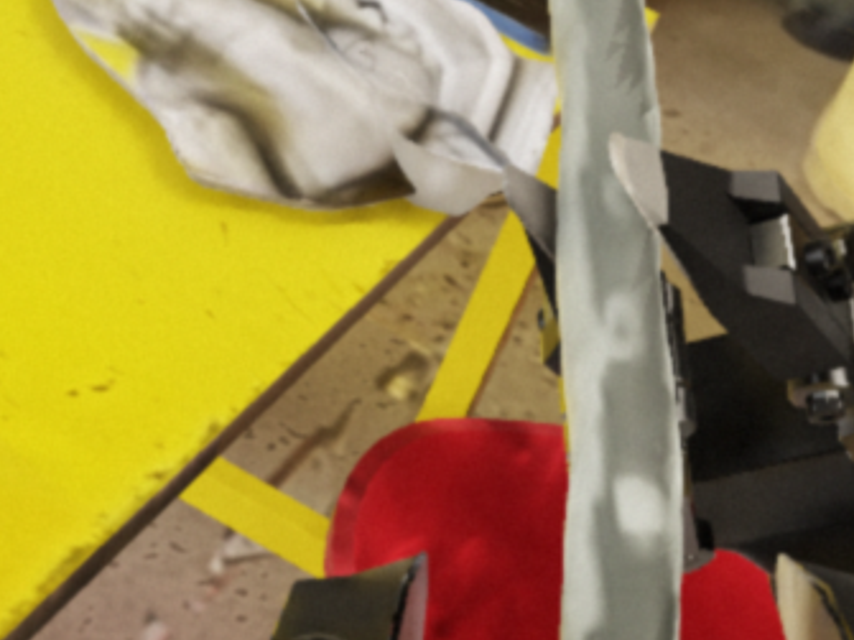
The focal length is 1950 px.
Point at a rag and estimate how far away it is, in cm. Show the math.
Location: (202, 57)
Endpoints: (87, 54), (552, 116)
Apparent size = √((552 - 87)² + (116 - 54)²) = 469 px
Actual size ≈ 17.1 cm
Distance = focal length · actual size / apparent size = 1950 · 17.1 / 469 = 71.1 cm
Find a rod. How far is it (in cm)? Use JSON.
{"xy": [613, 335], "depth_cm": 23.5}
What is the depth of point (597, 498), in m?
0.22
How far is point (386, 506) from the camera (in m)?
1.03
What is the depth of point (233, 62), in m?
0.69
